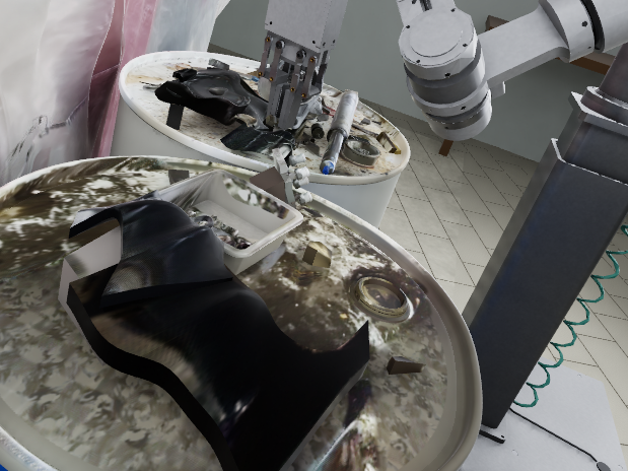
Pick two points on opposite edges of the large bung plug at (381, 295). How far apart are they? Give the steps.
True span ≈ 6.6 cm
Edges: (356, 283), (407, 308)
Apparent span = √((407 - 356)² + (308 - 283)²) = 57 px
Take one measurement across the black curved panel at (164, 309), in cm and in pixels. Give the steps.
True span ≈ 28.0 cm
Edges: (75, 251), (327, 416)
Apparent span = √((327 - 75)² + (416 - 251)²) = 301 px
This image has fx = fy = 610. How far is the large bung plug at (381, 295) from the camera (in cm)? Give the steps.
Depth = focal length · true span / apparent span = 610 · 6.6 / 57 = 70.6 cm
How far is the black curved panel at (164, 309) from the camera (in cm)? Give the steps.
Depth = focal length · true span / apparent span = 610 · 28.0 / 301 = 56.7 cm
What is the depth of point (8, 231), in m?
0.670
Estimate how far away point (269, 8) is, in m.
0.783
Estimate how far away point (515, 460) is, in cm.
119.1
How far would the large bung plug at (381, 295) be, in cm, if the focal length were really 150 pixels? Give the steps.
Depth = focal length · true span / apparent span = 150 · 6.6 / 57 = 17.4 cm
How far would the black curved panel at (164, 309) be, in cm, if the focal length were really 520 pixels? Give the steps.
Depth = focal length · true span / apparent span = 520 · 28.0 / 301 = 48.4 cm
